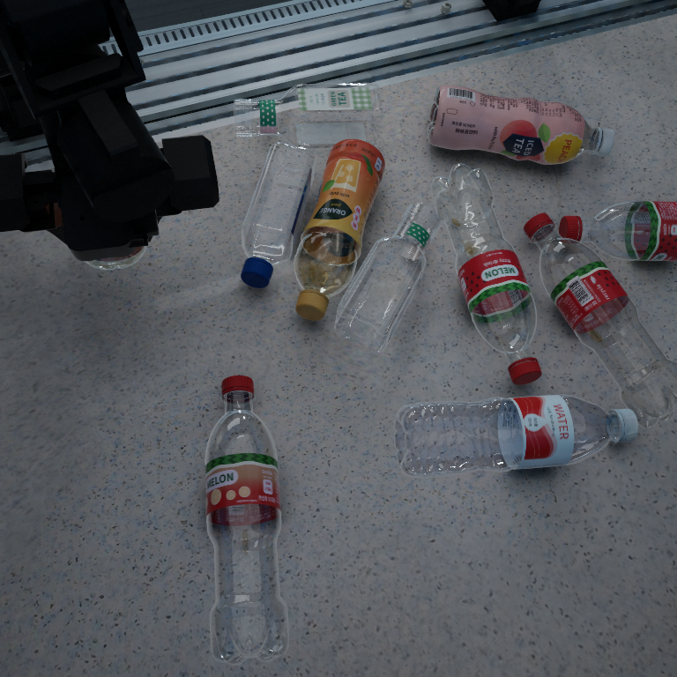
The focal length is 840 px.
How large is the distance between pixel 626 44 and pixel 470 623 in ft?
2.484

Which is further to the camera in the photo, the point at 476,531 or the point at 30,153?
the point at 30,153

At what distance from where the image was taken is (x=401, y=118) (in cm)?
97.9

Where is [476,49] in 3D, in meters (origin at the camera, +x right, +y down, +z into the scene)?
(0.175, -0.366, 1.061)

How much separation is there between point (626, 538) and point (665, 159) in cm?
46.6

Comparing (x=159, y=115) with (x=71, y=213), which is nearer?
(x=71, y=213)

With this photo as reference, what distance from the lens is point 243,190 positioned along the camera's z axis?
91.1 centimetres

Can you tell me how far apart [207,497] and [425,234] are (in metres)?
0.344

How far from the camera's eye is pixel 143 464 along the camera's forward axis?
0.757 metres

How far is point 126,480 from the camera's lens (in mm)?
749

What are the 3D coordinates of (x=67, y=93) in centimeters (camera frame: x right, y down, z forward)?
(-17.1, -15.5, 53.0)

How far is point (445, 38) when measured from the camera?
104.9 centimetres

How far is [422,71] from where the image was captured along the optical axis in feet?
3.395

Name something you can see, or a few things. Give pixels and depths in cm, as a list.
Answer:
- clear plastic bottle (234,633): 63.8 cm

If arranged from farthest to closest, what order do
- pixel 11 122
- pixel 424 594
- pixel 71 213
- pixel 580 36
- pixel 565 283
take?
pixel 580 36, pixel 11 122, pixel 565 283, pixel 424 594, pixel 71 213

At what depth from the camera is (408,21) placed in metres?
1.058

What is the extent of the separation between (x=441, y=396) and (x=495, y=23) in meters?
0.543

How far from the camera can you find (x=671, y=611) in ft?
2.407
